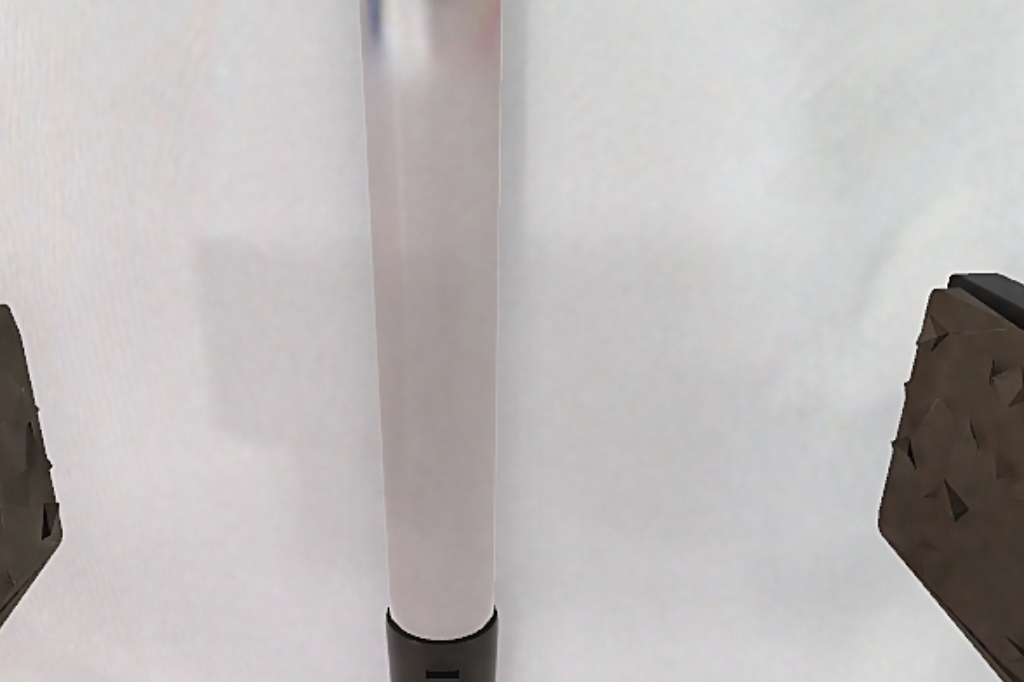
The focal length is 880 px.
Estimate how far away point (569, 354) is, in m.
0.115
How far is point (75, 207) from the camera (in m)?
0.107
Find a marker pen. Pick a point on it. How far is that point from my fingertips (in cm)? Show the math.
Where the fingertips would meet: at (466, 420), depth ≈ 8.2 cm
Marker pen: at (438, 585), depth ≈ 11.4 cm
Forward = object depth − fingertip depth = 11.4 − 8.2 = 3.2 cm
Right of the fingertips ≈ -0.2 cm
Down from the fingertips ≈ 2.1 cm
Straight-line distance = √(forward² + right² + down²) = √(3.2² + (-0.2)² + 2.1²) = 3.8 cm
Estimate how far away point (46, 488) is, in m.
0.083
